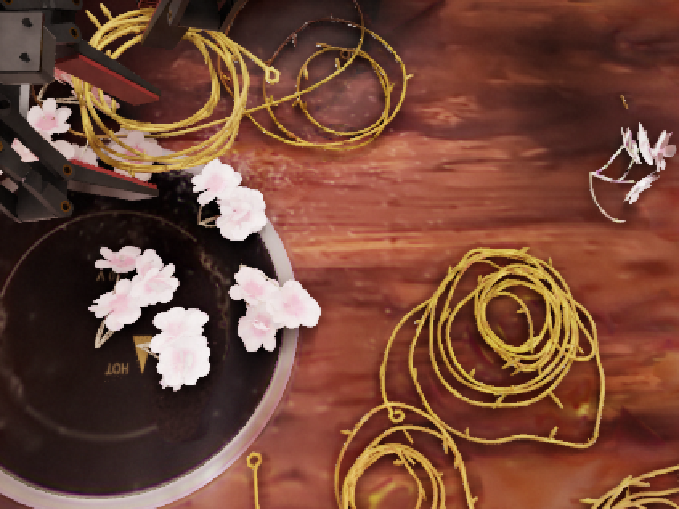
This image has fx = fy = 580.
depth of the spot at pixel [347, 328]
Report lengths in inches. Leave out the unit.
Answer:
20.6
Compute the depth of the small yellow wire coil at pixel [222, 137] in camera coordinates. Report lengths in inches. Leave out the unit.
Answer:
15.8
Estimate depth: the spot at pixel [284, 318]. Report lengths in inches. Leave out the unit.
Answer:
19.3
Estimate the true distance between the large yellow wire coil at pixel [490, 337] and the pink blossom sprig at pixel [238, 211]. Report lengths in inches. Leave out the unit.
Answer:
9.9
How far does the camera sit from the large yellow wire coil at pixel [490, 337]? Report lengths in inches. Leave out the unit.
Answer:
20.6
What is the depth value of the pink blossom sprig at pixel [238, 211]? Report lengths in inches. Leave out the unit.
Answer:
19.8
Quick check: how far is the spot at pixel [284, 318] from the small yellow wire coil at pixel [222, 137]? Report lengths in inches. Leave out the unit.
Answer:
6.5
